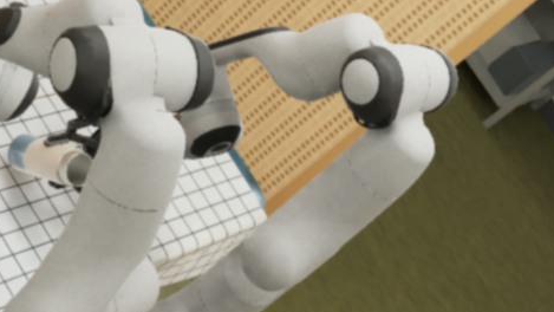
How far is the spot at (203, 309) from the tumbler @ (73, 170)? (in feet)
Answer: About 1.0 ft.
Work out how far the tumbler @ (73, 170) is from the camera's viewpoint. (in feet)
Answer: About 7.8 ft.
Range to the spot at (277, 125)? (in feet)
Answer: About 11.5 ft.
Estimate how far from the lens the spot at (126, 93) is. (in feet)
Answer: About 5.7 ft.
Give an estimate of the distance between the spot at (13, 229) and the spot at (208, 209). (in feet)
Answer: About 1.6 ft.
